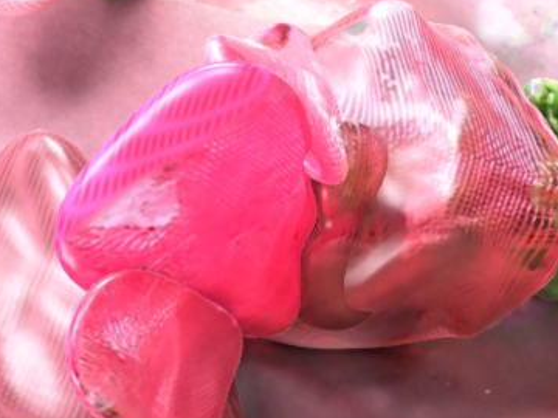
Q: From this vantage point, how far off is the spot at pixel 273,116?
[A] 187cm
[B] 331cm
A: A
Q: How far back from the lens is the pink sack at 129,240?
[A] 188cm
[B] 87cm
A: A
Q: In three-dimensional space, how far apart are the pink sack at 129,240 and the spot at pixel 425,41?
[A] 23cm
[B] 36cm
A: B
Q: What's the range from the camera to the spot at pixel 330,327?
[A] 90cm
[B] 425cm
[C] 196cm
A: C
